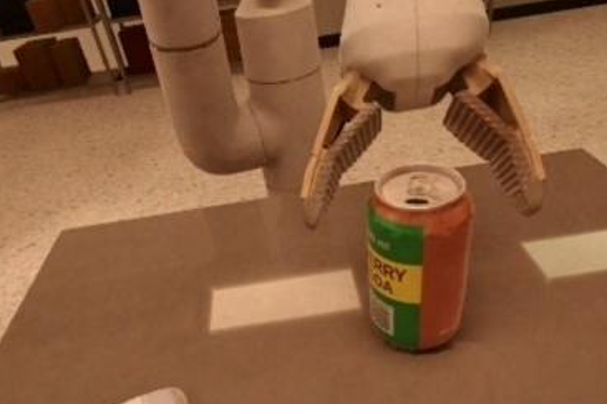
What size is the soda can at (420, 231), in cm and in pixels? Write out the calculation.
Physical size ≈ 12.9 cm
Opposite edges: (420, 162), (420, 349)
Size in pixels = 349 − 162 = 187 px
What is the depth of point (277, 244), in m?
0.469
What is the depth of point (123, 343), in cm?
38.7
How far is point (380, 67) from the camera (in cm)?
29.1
